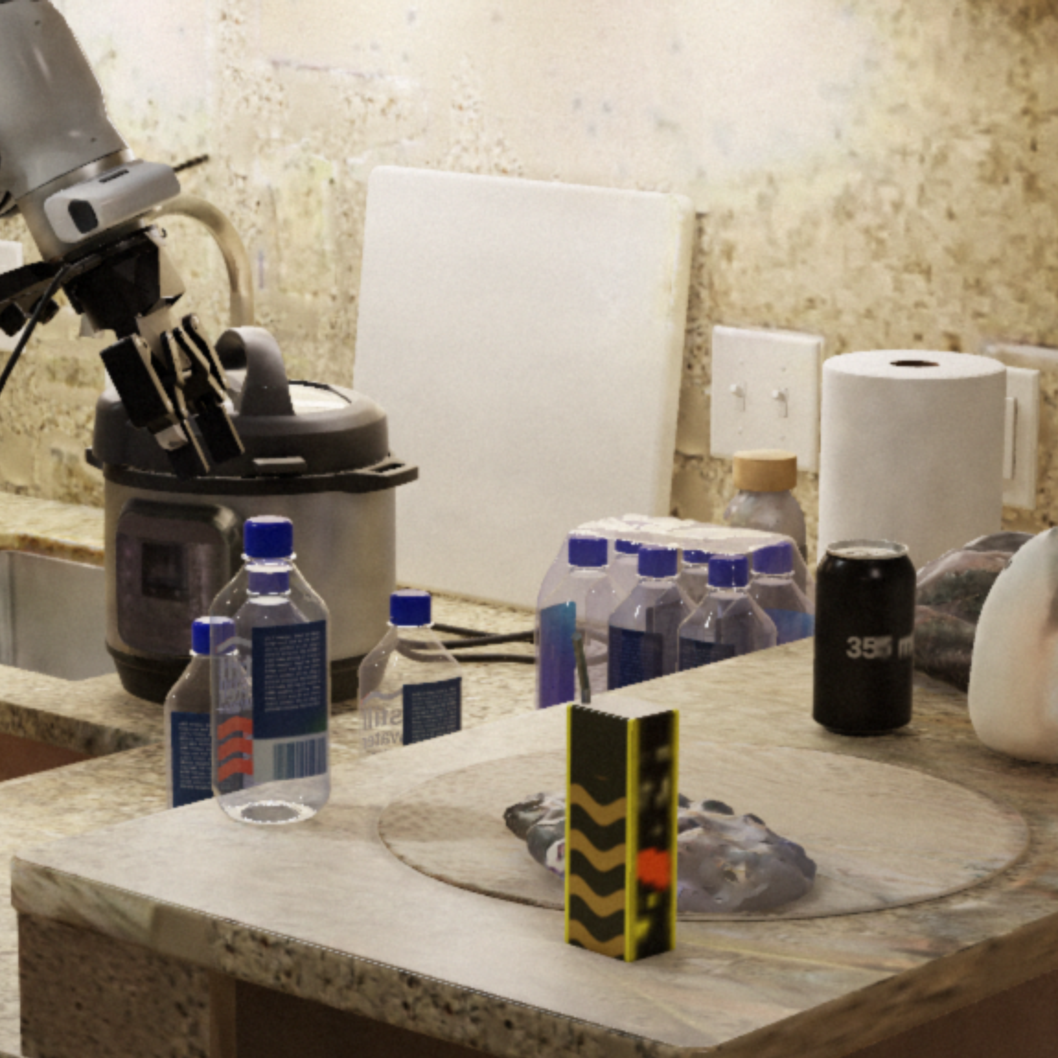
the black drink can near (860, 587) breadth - 7 cm
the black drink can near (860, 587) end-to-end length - 13 cm
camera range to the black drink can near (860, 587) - 244 cm
